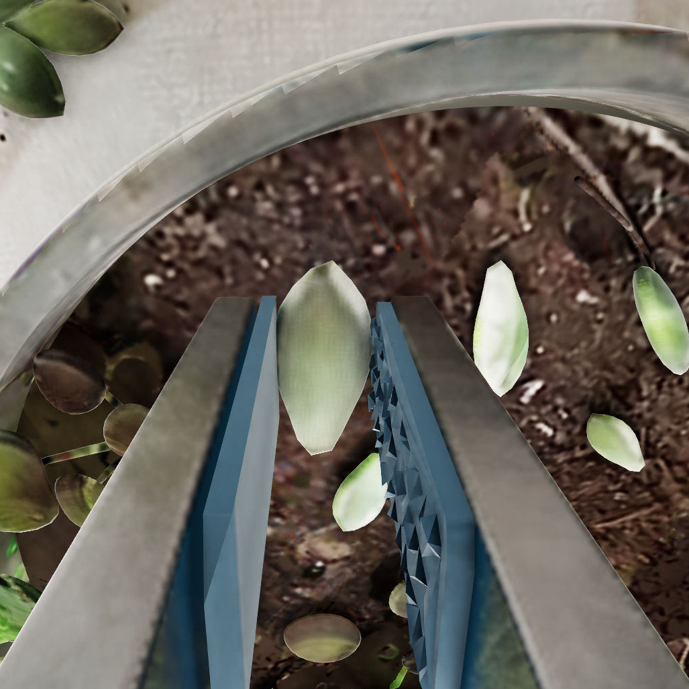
Determine the distance from the slender loose leaf at pixel (506, 359) to the green succulent cutting at pixel (11, 76). Round it. Reply in plain English.
About 15 cm.
How far away from the viewer does the small round leaf at pixel (321, 646) sit? Round it. Reply in plain English.
Estimated at 18 cm.
Could you figure out which of the green succulent cutting at pixel (11, 76) and the slender loose leaf at pixel (506, 359) is farther away? Reply in plain English.
The green succulent cutting is further.
The spot at pixel (433, 219) vs the short loose leaf at pixel (625, 447), which is nearer the lens? Reply in plain English.
The spot at pixel (433, 219) is in front.
Range to the spot at pixel (580, 279)? Round it. Reply in plain English.
Looks like 14 cm.
Depth estimate for the spot at pixel (633, 26), please. Round it. Reply in plain English.
It's about 9 cm away.
